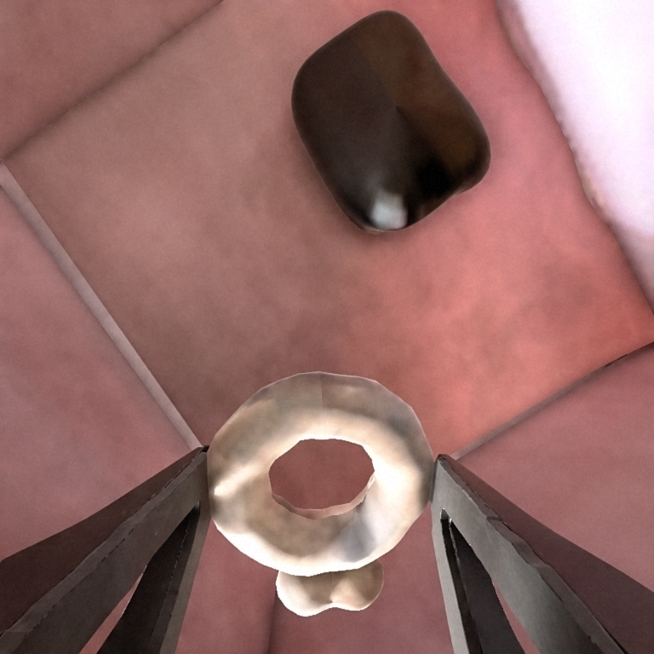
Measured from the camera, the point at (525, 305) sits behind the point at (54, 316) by 3.4 cm.
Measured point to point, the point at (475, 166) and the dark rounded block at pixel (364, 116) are 6.0 cm apart.
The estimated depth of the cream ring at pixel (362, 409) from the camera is 8.0 cm.
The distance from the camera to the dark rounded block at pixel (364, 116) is 15.1 cm.
